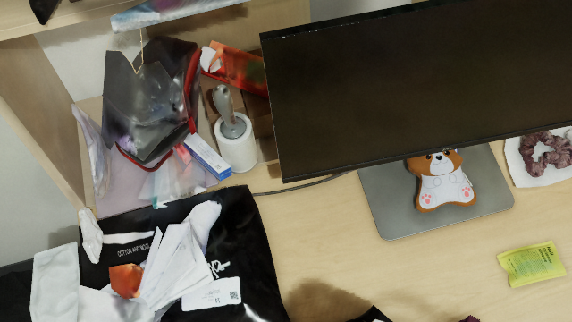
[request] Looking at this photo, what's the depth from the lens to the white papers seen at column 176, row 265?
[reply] ~109 centimetres
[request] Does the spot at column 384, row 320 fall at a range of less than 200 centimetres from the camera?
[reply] yes
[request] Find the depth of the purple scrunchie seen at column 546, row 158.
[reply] ~122 centimetres
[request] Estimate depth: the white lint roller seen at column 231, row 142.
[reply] ~115 centimetres
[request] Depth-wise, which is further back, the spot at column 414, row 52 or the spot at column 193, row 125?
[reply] the spot at column 193, row 125
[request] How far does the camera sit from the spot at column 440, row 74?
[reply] ~89 centimetres
